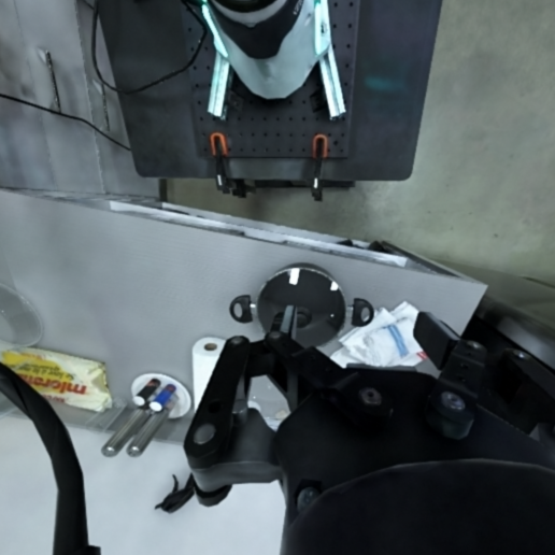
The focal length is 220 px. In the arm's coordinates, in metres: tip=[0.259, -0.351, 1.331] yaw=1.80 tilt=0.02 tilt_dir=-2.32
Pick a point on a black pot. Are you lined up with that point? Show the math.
Black pot: at (353, 314)
Where the gripper would land: (320, 220)
Gap right in the image ≈ 0.082 m
Gap up in the image ≈ -0.185 m
Image right, in the arm's axes = (cos(yaw), sin(yaw)) = (cos(1.80), sin(1.80)) = (-0.227, 0.974)
Image up, in the arm's axes = (-sin(yaw), cos(yaw)) = (-0.974, -0.227)
Move = gap right * image right + gap up * image up = 0.082 * (-0.227, 0.974) + (-0.185) * (-0.974, -0.227) = (0.162, 0.122) m
Goal = tip + move = (0.259, -0.351) + (0.162, 0.122) = (0.421, -0.229) m
Distance to move = sqrt(0.162^2 + 0.122^2) = 0.203 m
Lined up (within 0.02 m)? 0.203 >= 0.02, so no
